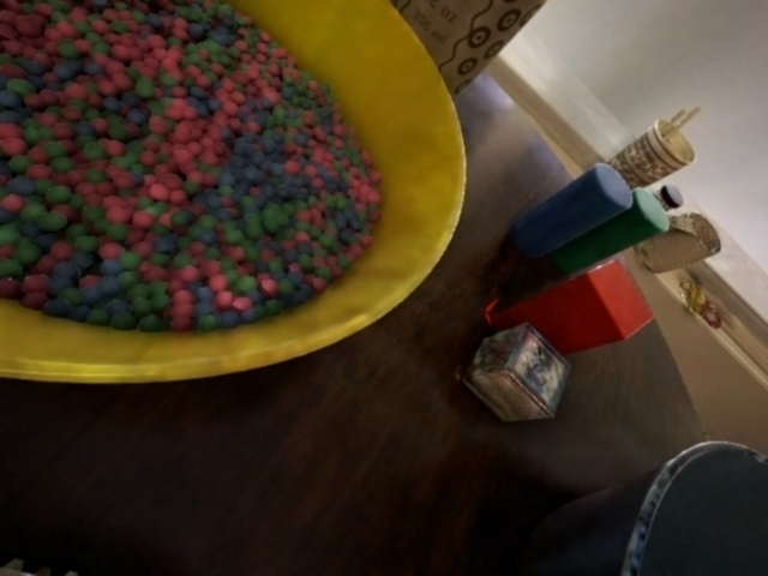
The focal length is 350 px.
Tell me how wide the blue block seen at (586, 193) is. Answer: 1.1 inches
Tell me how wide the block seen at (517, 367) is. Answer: 1.8 inches
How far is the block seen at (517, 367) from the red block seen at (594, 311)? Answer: 1.5 inches
